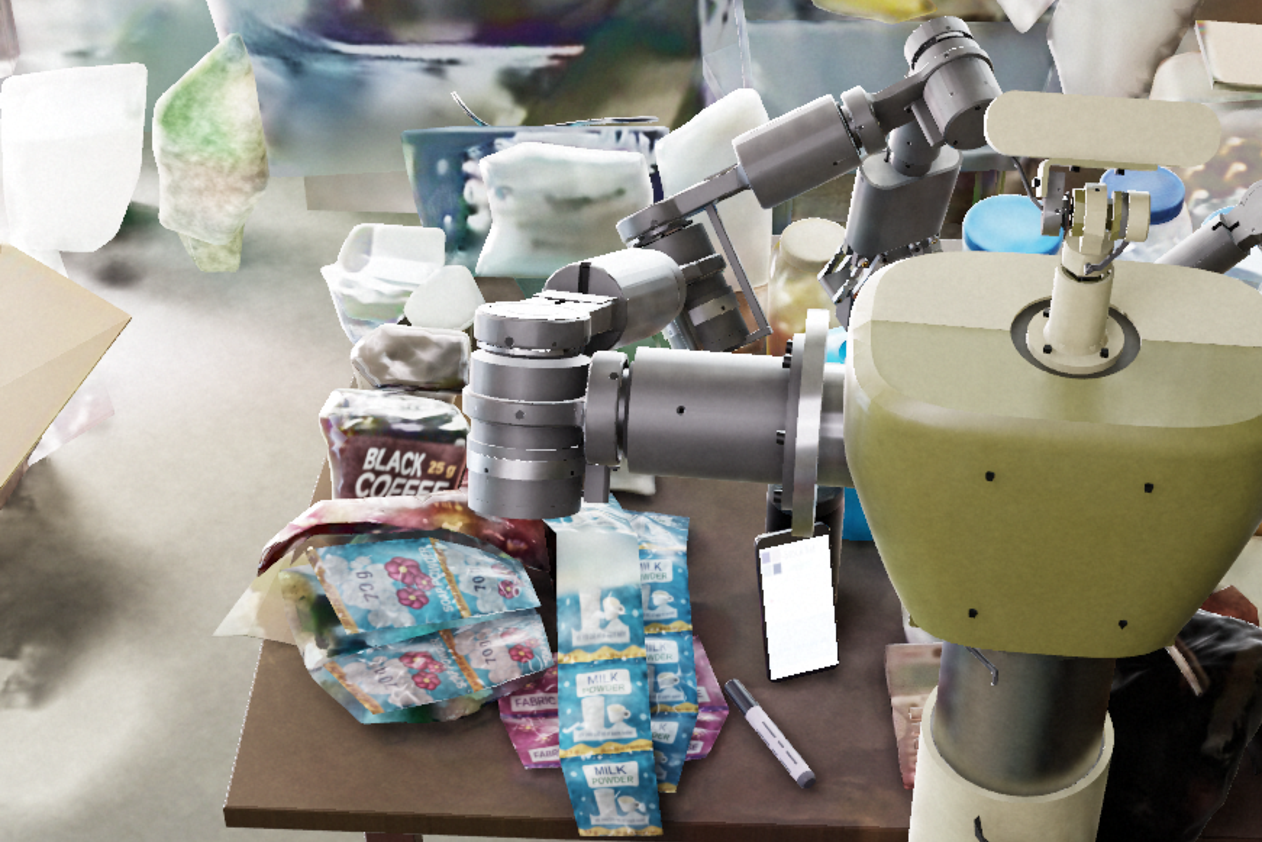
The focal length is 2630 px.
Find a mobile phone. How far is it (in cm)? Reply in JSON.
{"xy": [810, 645], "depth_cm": 248.6}
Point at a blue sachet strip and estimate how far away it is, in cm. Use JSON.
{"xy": [612, 658], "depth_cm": 243.4}
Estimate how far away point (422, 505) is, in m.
2.514
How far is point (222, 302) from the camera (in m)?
3.993
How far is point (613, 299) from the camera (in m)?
1.991
